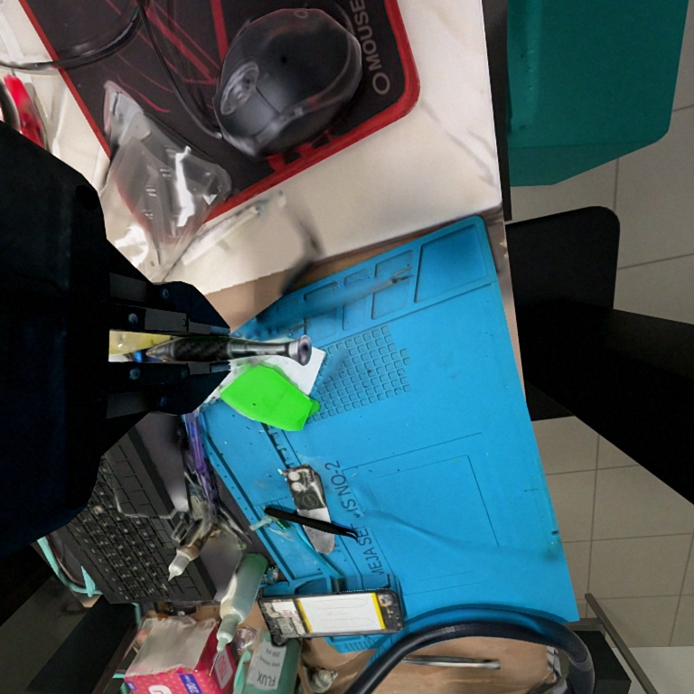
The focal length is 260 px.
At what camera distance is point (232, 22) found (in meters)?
0.16

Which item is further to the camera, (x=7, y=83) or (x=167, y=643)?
(x=167, y=643)

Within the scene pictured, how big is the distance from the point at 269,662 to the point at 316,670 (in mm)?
117

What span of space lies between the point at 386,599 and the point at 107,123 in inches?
19.57

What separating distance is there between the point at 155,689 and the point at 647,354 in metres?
0.75

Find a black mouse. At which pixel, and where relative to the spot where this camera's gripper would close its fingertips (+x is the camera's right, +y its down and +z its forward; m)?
[288,60], offset (0.053, -0.148, -0.019)

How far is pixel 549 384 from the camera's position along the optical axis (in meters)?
0.54

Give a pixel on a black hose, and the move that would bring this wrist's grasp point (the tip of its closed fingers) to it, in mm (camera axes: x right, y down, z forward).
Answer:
(492, 623), offset (241, 300, 133)

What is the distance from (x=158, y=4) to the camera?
0.530ft

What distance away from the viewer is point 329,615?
312mm

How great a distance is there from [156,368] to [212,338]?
0.151ft

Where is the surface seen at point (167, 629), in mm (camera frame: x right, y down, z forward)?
(-233, 367, 343)

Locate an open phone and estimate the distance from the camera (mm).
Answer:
[322,616], 313 mm

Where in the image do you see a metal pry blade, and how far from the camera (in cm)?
(314, 503), 27.6 cm

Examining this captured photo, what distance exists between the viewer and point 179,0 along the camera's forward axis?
160 mm

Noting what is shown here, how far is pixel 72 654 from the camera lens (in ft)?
0.99

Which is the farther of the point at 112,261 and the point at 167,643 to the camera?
the point at 167,643

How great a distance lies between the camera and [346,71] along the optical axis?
151 mm

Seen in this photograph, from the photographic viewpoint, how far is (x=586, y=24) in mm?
460

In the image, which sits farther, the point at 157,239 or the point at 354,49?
the point at 157,239

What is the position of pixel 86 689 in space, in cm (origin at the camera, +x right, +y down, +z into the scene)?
(-28.0, 36.8, 28.4)
